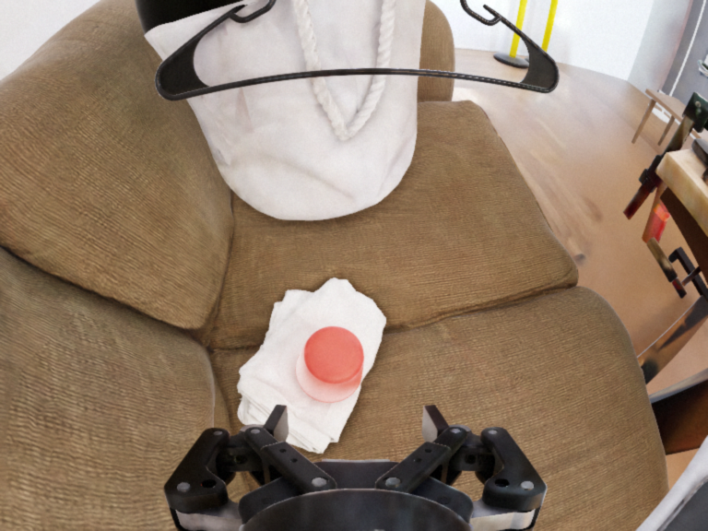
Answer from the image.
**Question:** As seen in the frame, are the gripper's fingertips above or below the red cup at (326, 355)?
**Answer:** The gripper's fingertips appear below the red cup at (326, 355) in the frame.

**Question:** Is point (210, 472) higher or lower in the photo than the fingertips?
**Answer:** In the photo, point (210, 472) appears lower than the fingertips.

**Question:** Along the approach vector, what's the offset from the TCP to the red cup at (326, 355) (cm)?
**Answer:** Something like 8.6 centimeters.

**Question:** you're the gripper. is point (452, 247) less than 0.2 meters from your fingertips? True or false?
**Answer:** False

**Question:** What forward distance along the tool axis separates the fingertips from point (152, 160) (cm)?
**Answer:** Looks like 11.6 centimeters.

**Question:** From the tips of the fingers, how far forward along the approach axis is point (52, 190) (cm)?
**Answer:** 0.6 centimeters forward.

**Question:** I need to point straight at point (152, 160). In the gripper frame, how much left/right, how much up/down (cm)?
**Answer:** You'd move 24.6 centimeters left and 23.0 centimeters up.

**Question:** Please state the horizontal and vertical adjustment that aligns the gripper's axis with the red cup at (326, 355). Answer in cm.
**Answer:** You'd move 2.5 centimeters left and 2.0 centimeters up.

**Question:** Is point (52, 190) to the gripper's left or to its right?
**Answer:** Left for point (52, 190).

